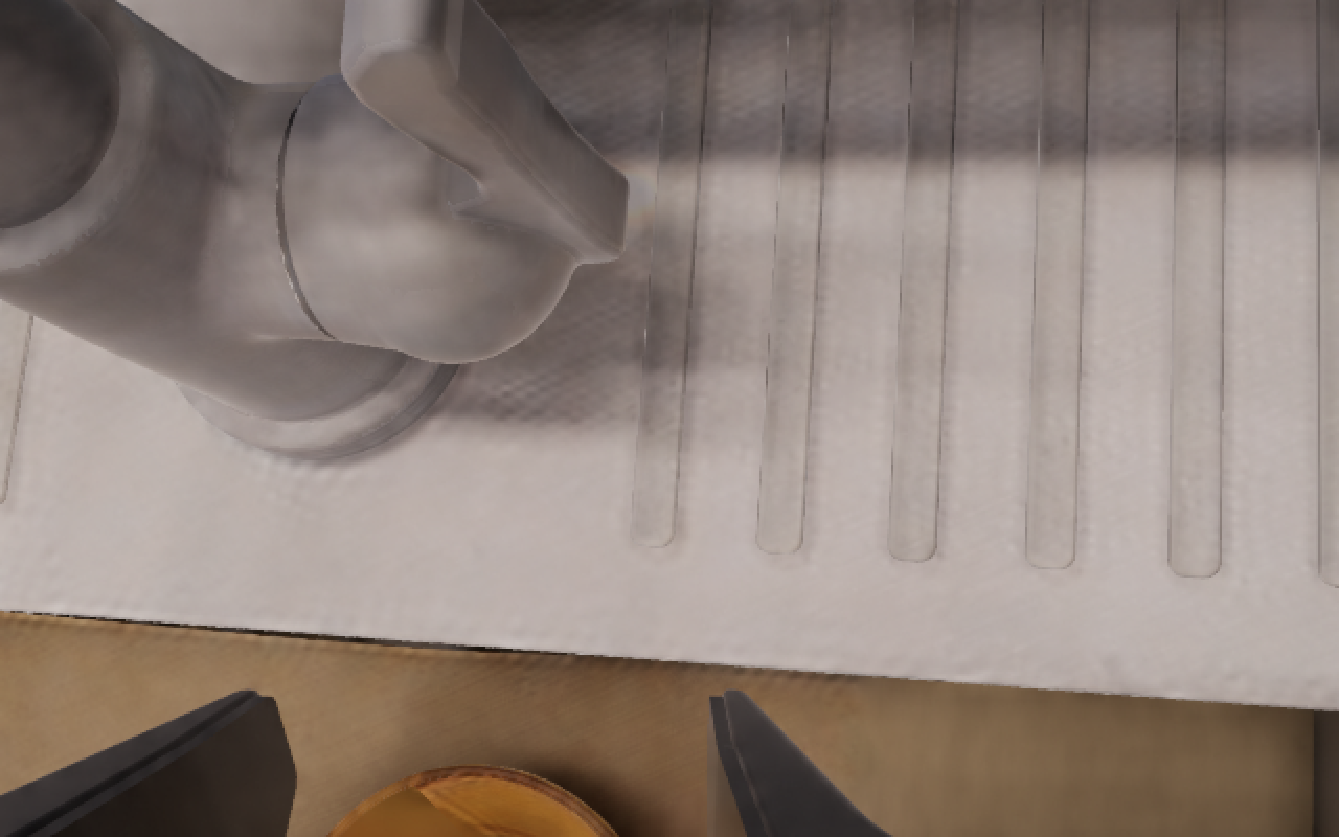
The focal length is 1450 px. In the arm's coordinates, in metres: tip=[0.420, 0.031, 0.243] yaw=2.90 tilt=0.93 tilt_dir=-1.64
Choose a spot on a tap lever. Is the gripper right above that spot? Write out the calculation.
Tap lever: at (427, 153)
Spot straight below the gripper: (800, 696)
Gap right in the picture ≈ -0.020 m
Gap up in the picture ≈ 0.059 m
Picture right, in the arm's axes = (cos(yaw), sin(yaw)) = (cos(2.90), sin(2.90)) = (-0.971, 0.239)
Picture up, in the arm's axes = (-sin(yaw), cos(yaw)) = (-0.239, -0.971)
Move = gap right * picture right + gap up * picture up = -0.020 * (-0.971, 0.239) + 0.059 * (-0.239, -0.971) = (0.005, -0.062) m
Goal = tip + move = (0.420, 0.031) + (0.005, -0.062) = (0.425, -0.031) m
Distance to move = sqrt(0.005^2 + (-0.062)^2) = 0.062 m
Lined up (within 0.02 m)? 0.062 >= 0.02, so no
